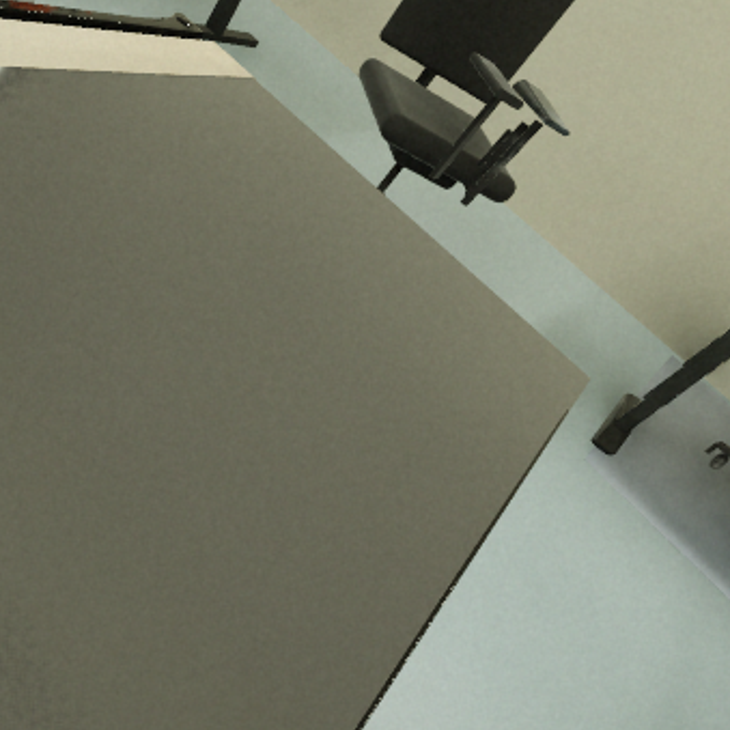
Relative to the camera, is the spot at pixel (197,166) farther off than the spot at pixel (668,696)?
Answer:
No
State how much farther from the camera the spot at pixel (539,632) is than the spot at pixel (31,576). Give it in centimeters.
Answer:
~158.6 cm
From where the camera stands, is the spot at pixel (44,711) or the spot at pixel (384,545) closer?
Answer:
The spot at pixel (44,711)
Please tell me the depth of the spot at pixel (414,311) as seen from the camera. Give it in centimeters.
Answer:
~46.4 cm
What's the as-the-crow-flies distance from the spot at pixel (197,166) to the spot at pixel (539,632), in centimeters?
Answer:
~159.1 cm
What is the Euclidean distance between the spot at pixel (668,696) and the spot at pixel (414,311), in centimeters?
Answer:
~177.2 cm
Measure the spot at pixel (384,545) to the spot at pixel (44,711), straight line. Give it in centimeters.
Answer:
~15.2 cm
